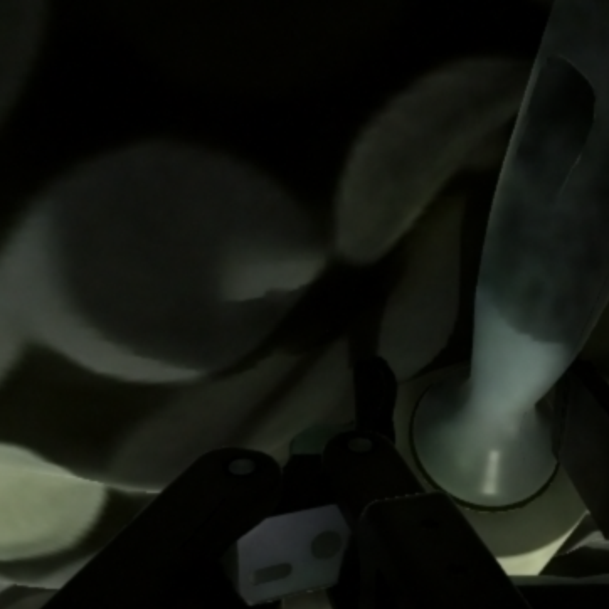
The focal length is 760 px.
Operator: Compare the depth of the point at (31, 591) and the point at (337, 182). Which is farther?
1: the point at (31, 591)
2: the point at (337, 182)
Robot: 1
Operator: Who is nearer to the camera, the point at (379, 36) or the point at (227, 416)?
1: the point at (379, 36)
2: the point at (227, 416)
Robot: 1
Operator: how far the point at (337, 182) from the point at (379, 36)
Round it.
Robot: 2 cm
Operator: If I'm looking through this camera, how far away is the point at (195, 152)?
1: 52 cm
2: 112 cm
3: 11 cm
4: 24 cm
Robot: 3
